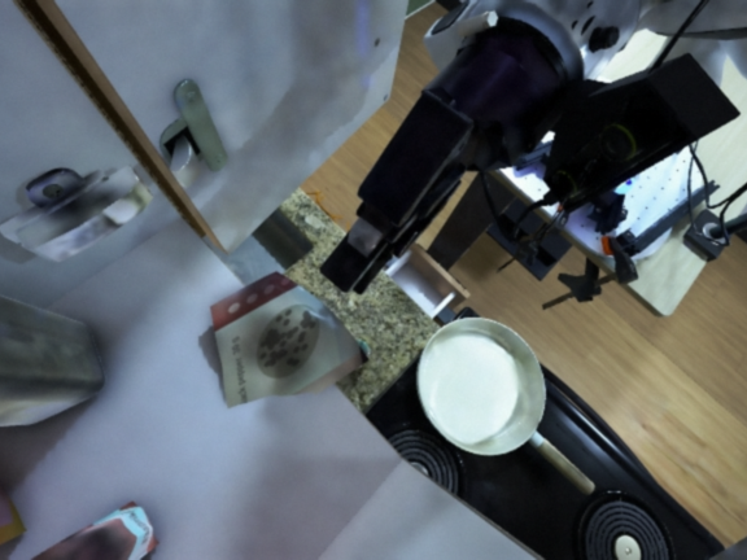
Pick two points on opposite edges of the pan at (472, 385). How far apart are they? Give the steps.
Physical size ~ 23.6 cm
Opposite edges: (448, 440), (545, 396)
Size in the image = sqrt((545 - 448)**2 + (440 - 396)**2) = 107 px
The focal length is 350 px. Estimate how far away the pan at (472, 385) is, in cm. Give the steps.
Distance = focal length * physical size / size in the image = 350 * 23.6 / 107 = 77.2 cm
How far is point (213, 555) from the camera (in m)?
0.191
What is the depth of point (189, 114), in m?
0.186
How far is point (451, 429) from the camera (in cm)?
77.1
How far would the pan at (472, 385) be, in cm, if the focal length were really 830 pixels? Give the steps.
Distance = focal length * physical size / size in the image = 830 * 23.6 / 107 = 183.1 cm
